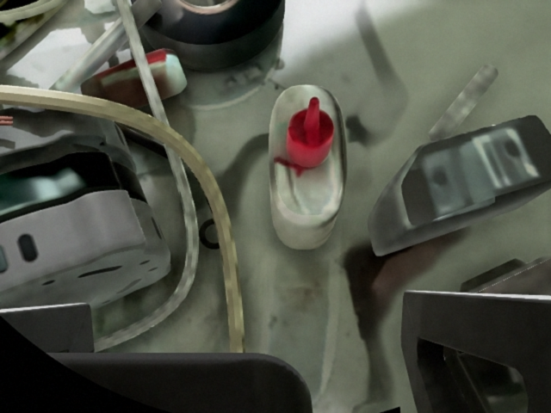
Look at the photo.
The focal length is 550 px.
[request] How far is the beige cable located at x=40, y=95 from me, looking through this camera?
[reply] about 173 millimetres
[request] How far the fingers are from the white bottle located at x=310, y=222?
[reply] about 75 millimetres
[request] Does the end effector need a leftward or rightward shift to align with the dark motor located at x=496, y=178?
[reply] right
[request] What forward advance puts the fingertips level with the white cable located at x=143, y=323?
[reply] about 90 millimetres
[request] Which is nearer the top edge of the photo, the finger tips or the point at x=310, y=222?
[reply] the point at x=310, y=222
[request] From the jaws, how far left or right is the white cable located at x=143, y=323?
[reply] left 49 millimetres
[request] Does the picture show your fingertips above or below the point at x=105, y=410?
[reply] above
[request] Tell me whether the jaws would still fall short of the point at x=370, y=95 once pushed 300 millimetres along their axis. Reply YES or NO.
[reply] NO
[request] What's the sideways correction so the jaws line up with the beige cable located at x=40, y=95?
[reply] left 67 millimetres
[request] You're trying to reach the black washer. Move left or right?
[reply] left
